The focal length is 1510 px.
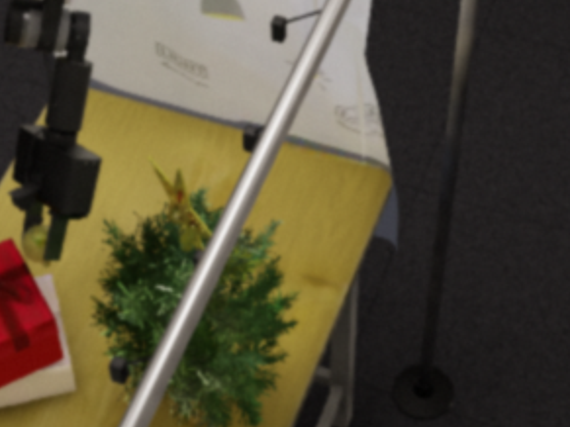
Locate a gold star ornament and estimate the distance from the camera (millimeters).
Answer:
[181,202], 1746 millimeters

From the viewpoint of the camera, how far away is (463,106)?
226.8 centimetres

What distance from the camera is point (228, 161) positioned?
7.810 ft

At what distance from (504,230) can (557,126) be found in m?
0.314

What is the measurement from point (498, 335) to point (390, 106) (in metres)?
0.635

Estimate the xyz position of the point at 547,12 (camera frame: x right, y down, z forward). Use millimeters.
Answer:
(612, -469, 3576)

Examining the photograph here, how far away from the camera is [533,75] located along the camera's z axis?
3461mm

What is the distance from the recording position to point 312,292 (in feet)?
7.319

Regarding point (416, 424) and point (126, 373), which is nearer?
point (126, 373)

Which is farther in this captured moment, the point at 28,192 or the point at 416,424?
the point at 416,424

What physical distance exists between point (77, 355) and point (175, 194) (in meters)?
0.508

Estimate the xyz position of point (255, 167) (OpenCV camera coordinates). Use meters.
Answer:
(-0.024, -0.037, 1.214)

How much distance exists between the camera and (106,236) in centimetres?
229.8

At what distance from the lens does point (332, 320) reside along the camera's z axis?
86.70 inches

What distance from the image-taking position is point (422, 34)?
11.621 feet

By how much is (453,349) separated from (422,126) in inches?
22.83

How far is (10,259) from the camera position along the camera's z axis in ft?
6.732
